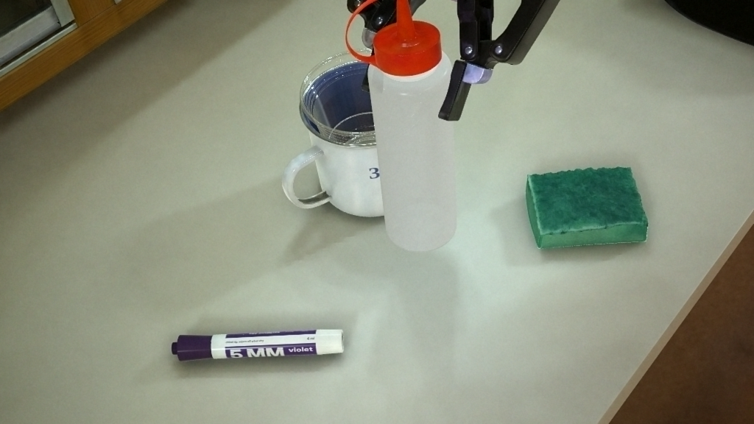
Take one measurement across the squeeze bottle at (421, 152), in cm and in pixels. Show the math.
Actual span ≈ 5.1 cm
Edge pixels: (377, 158), (454, 149)
Span in the image = √((454 − 377)² + (158 − 149)²) = 78 px
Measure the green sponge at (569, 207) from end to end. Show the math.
Actual span ≈ 8.6 cm
Edge pixels: (527, 210), (641, 203)
Span in the image = √((641 − 527)² + (210 − 203)²) = 114 px
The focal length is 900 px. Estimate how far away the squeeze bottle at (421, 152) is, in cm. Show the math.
Depth = focal length × actual span / span in the image = 900 × 5.1 / 78 = 58.8 cm
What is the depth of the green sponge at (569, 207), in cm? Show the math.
Depth = focal length × actual span / span in the image = 900 × 8.6 / 114 = 67.9 cm
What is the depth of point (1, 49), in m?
0.710
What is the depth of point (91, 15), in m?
0.759
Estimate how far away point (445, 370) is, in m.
0.621
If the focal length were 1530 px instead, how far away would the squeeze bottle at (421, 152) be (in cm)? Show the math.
Depth = focal length × actual span / span in the image = 1530 × 5.1 / 78 = 100.0 cm
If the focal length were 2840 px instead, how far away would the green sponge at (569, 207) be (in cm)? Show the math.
Depth = focal length × actual span / span in the image = 2840 × 8.6 / 114 = 214.2 cm
